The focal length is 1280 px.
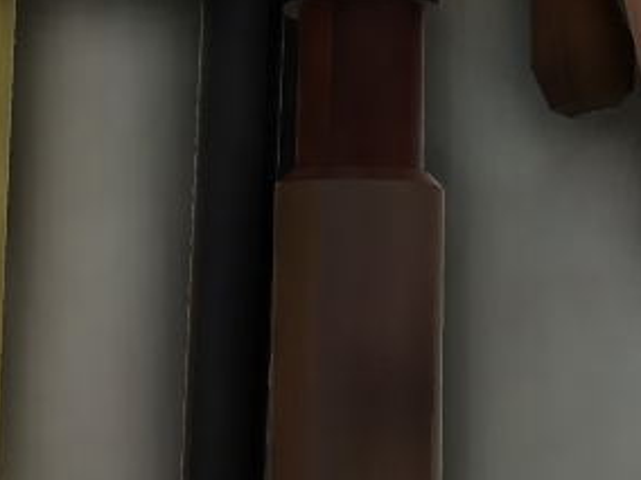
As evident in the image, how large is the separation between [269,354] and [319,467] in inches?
0.55

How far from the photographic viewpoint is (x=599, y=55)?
0.11 m

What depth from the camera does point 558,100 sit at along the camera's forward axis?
10.9 centimetres

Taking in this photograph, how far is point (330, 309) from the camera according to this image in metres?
0.10

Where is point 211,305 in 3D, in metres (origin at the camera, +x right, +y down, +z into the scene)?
(-0.009, 0.006, 0.109)

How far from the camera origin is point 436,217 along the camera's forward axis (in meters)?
0.10

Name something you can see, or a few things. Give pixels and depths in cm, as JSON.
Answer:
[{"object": "small makeup brush", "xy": [565, 64], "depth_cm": 10.8}, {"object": "brown lip gloss tube", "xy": [330, 285], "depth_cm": 10.2}]

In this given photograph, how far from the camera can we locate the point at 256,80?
11.0 centimetres

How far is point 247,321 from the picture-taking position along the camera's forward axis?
0.11 metres

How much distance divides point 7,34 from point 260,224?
1.12 inches

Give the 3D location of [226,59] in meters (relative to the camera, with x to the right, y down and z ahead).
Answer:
(-0.008, -0.016, 0.110)

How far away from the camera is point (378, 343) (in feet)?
0.33

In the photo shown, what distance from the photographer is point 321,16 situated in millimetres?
106
